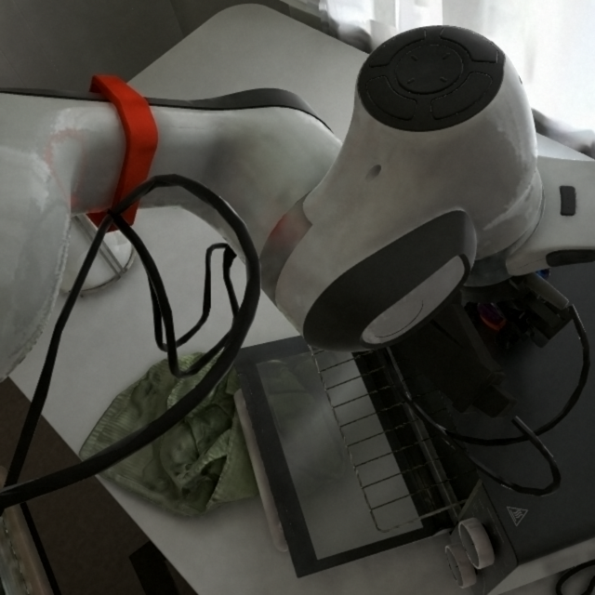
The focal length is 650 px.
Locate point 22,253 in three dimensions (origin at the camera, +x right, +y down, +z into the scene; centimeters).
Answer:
(-8.6, -1.4, 20.4)

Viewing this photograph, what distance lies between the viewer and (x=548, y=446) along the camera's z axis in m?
0.56

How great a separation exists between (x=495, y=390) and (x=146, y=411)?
0.56 meters

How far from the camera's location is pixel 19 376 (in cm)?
93.4

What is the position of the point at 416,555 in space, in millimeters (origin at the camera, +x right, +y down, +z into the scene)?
(132, 284, 721)

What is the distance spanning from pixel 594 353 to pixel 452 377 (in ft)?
0.75

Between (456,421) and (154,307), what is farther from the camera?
(456,421)

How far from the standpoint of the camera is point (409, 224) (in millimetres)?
329

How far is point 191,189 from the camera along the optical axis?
0.28 metres

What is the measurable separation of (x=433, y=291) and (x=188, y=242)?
701mm

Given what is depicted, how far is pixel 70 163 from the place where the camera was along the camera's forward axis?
10.76 inches

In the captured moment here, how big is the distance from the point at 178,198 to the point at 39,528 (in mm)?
1471

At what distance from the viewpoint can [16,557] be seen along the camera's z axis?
78.5 centimetres

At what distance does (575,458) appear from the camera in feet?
1.80

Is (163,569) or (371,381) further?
(163,569)

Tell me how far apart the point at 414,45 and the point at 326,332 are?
150mm

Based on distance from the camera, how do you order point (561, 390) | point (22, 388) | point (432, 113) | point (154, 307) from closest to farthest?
point (432, 113), point (154, 307), point (561, 390), point (22, 388)

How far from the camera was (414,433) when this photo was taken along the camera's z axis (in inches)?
30.10

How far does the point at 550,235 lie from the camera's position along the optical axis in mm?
406

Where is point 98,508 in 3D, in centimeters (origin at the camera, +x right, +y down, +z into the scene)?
(-48.6, 51.3, 159.4)

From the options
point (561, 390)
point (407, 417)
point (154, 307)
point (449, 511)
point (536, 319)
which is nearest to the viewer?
point (154, 307)

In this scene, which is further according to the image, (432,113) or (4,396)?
(4,396)

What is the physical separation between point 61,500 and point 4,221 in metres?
1.59
